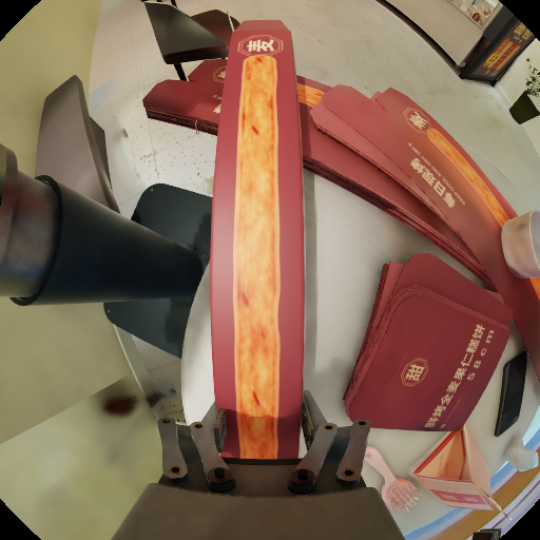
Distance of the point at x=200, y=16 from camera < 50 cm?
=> No.
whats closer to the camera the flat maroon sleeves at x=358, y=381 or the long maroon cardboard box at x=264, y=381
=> long maroon cardboard box
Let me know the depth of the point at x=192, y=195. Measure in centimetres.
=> 75.8
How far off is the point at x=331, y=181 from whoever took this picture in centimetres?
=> 25.1
